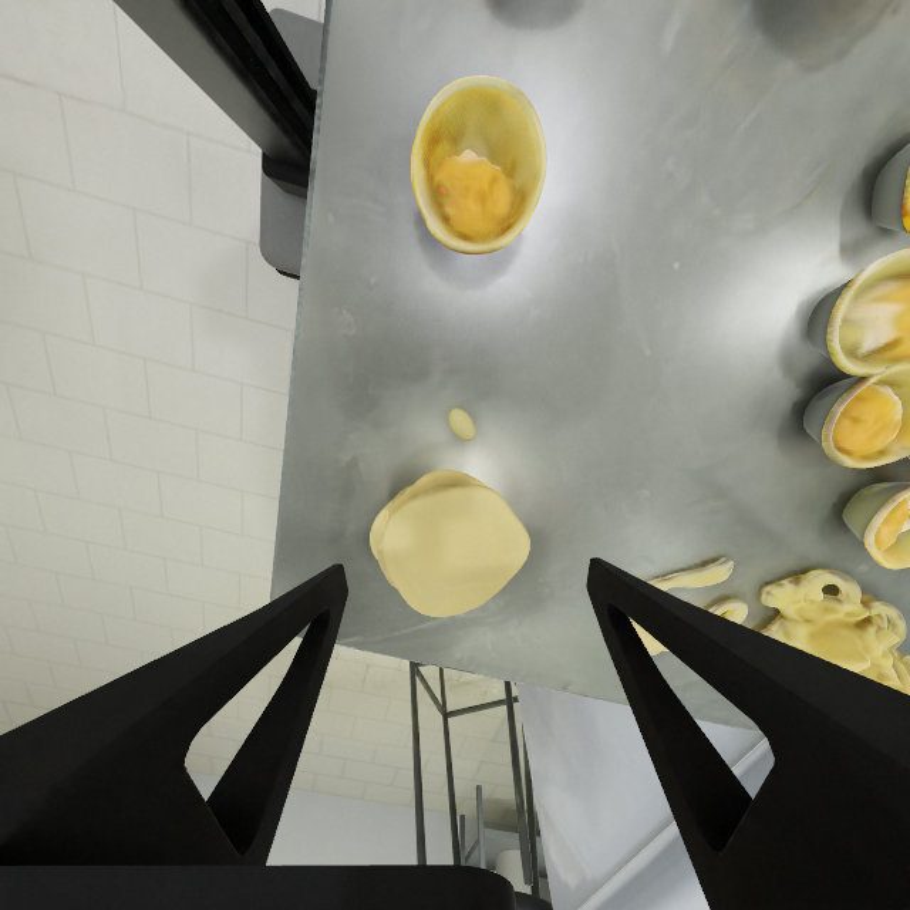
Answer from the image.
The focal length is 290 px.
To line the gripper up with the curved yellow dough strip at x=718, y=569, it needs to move 168 mm to the right.
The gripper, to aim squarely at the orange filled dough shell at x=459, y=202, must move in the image up.
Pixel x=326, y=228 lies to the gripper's left.
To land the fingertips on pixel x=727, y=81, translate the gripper 104 mm to the right, 179 mm up and 75 mm forward.
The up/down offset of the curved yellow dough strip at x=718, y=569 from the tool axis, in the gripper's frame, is 57 mm down.
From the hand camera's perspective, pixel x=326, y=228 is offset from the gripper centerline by 131 mm up.
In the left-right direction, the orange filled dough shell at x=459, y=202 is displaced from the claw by 3 mm to the left.
